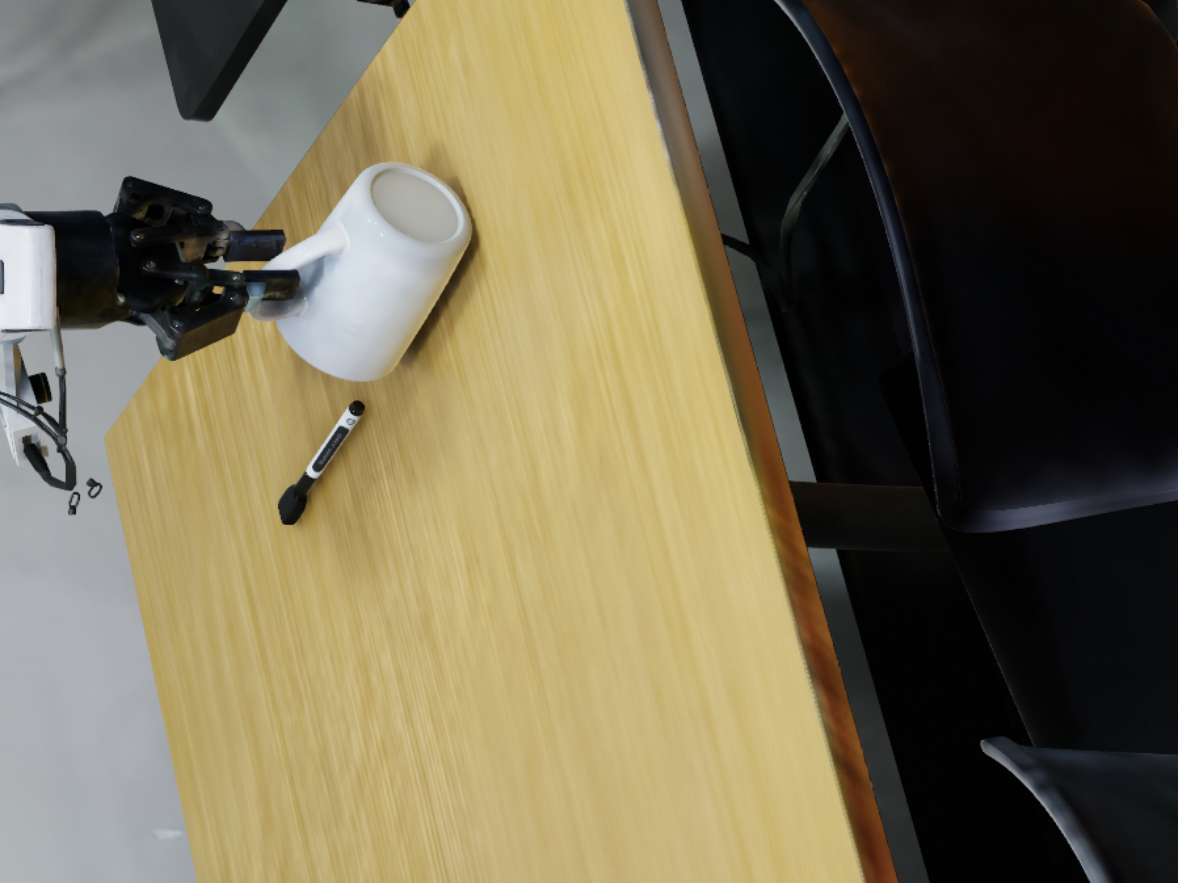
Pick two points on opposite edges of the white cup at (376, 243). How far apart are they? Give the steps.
Actual size ≈ 14.3 cm
Edge pixels: (301, 356), (425, 170)
Size in pixels = √((425 - 301)² + (356 - 170)²) = 224 px
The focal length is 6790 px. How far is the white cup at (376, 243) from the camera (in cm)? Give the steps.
Distance = focal length · actual size / size in pixels = 6790 · 14.3 / 224 = 433.5 cm
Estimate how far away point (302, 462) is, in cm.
450.0
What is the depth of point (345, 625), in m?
4.427
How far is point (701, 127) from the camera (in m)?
5.429
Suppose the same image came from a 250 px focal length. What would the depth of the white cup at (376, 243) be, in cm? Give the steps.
Distance = focal length · actual size / size in pixels = 250 · 14.3 / 224 = 16.0 cm
